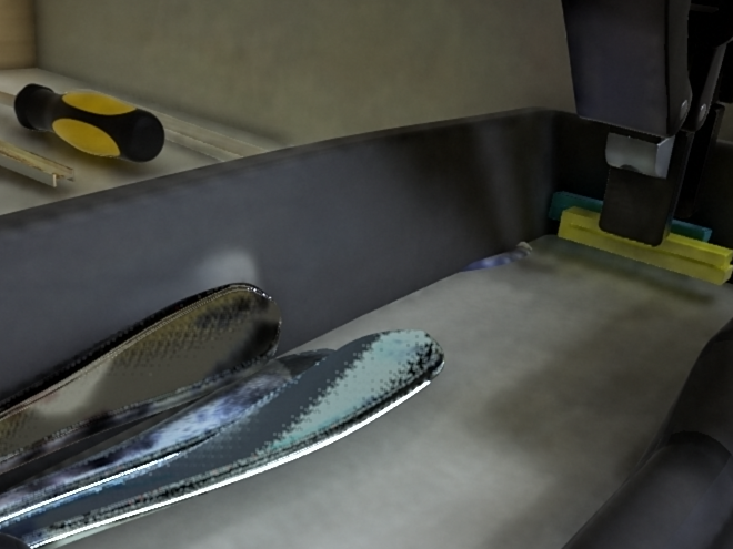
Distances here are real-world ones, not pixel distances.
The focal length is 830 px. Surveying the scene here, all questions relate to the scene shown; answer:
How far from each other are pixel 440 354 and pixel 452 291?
0.256ft

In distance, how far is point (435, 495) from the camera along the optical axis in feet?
0.543

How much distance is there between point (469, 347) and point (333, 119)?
237mm

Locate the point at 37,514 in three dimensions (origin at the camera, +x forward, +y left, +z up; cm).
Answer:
(12.2, 5.0, -3.6)

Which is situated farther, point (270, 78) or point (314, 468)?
point (270, 78)

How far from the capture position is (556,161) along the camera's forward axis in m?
0.327

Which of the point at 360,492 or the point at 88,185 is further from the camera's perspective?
the point at 88,185

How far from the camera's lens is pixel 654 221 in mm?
266

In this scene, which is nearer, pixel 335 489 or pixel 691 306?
pixel 335 489

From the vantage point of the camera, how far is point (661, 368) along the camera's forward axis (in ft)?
0.751

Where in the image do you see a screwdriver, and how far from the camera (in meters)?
(72, 111), 0.381 meters

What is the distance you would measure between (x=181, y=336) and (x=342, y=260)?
61 millimetres

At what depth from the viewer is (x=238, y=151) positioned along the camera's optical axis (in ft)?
1.355

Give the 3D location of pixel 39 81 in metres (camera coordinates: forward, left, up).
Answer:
(0.540, 0.213, 0.126)

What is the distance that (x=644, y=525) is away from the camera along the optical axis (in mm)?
141

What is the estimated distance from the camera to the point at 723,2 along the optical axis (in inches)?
8.91

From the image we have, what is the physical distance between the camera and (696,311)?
0.270 metres

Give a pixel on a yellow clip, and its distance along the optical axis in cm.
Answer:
(718,257), 27.3 cm

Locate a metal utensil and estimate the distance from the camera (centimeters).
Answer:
[117,393], 15.9 centimeters

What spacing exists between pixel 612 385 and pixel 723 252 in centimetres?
8.5
